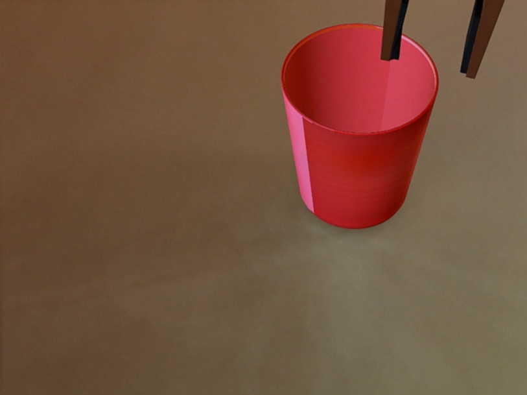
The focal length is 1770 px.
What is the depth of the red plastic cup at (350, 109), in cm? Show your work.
True span ~ 10.0 cm
Edge pixels: (318, 217), (376, 25)
Span in the image = sqrt((376 - 318)**2 + (217 - 25)**2) = 201 px
Distance from the camera = focal length * true span / span in the image = 1770 * 10.0 / 201 = 88.1 cm
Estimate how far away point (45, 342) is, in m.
0.843
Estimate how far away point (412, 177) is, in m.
0.919
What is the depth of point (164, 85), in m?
0.956
